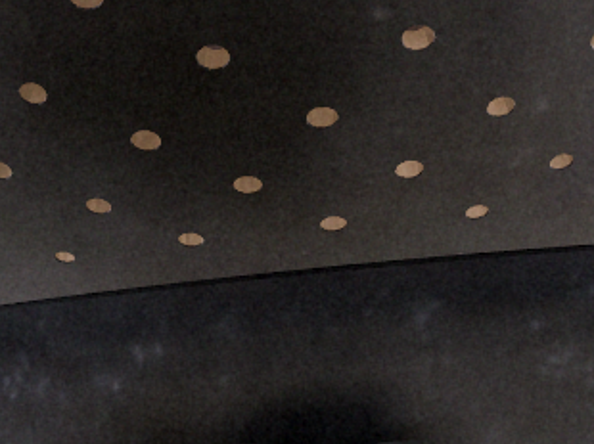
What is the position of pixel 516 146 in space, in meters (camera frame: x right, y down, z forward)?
(0.033, -0.012, 0.085)

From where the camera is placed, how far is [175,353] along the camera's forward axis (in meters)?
0.109

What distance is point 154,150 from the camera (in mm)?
84

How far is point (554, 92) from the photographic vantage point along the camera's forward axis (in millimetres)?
75

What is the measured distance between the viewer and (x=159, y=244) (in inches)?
4.03

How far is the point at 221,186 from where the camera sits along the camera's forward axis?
0.091 m

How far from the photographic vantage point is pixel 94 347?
0.111 metres

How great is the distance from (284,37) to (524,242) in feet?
0.212

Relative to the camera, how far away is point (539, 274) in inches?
4.23

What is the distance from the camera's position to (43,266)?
10.6 cm

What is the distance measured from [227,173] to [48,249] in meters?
0.040

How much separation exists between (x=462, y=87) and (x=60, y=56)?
5.3cm

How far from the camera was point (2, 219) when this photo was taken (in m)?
0.093

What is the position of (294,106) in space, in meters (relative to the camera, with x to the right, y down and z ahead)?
(-0.001, -0.016, 0.078)

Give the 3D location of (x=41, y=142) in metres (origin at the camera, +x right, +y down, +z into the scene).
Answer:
(-0.038, -0.013, 0.080)
